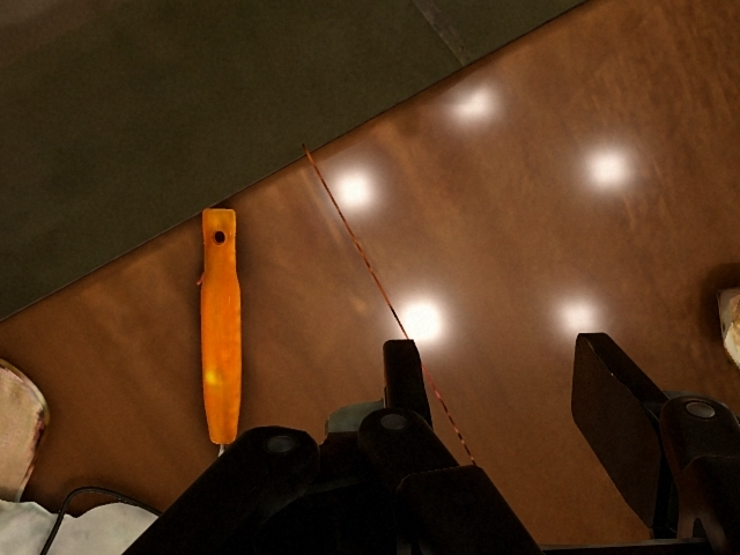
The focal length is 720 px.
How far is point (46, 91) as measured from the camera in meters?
1.029

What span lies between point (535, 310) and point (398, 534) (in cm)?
24.2

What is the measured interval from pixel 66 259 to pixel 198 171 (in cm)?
24.0

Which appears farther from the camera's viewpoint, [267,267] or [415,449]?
[267,267]

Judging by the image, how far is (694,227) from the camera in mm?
328

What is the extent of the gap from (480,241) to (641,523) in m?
0.167

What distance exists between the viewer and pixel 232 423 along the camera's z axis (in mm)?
321

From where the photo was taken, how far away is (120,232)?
1081 mm

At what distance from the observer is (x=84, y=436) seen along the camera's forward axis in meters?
0.332

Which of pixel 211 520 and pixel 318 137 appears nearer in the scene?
pixel 211 520

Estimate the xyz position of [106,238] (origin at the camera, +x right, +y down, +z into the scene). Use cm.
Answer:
(-39.3, -5.8, 108.2)

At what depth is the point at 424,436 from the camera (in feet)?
0.381

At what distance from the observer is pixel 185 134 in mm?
1054

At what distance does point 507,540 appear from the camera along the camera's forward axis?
0.277 feet

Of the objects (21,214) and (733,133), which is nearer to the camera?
(733,133)

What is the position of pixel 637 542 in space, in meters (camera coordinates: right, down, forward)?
(0.035, 0.035, 0.095)

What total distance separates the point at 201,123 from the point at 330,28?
230 millimetres
